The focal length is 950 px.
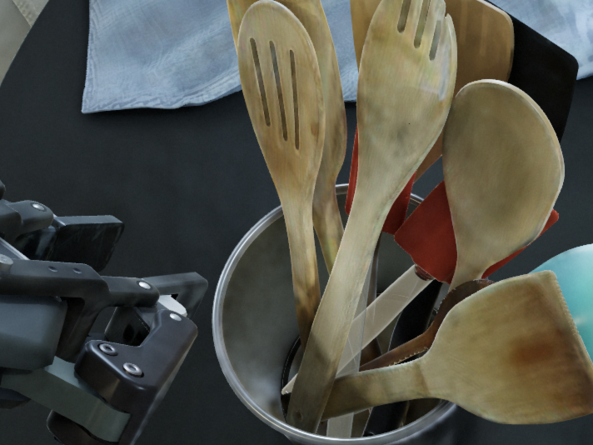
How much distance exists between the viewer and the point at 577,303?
0.38m

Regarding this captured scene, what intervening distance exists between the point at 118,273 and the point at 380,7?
35.0 centimetres

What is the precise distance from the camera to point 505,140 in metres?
0.40

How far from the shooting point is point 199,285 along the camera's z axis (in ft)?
1.12

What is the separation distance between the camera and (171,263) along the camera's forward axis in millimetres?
694

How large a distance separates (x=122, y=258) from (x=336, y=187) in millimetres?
243

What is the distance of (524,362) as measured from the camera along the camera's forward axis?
1.239 ft

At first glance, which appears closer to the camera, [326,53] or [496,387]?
[496,387]

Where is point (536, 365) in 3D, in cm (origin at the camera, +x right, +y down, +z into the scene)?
(9.5, 5.6, 37.1)

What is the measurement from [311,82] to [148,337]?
7.55 inches

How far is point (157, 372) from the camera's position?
10.07 inches

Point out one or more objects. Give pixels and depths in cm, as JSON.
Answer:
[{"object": "wooden fork", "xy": [392, 91], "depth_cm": 43.0}, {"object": "wooden spatula", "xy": [496, 372], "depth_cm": 39.7}, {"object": "wooden spoon", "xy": [488, 149], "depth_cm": 40.9}]

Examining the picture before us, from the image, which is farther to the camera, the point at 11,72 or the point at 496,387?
the point at 11,72

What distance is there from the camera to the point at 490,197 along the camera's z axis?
0.42 metres

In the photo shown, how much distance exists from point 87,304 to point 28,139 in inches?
19.94

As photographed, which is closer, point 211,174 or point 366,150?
point 366,150

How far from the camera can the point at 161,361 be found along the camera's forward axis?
0.26 m

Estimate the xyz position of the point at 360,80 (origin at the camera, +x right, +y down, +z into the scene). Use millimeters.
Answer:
(30, -66, 444)
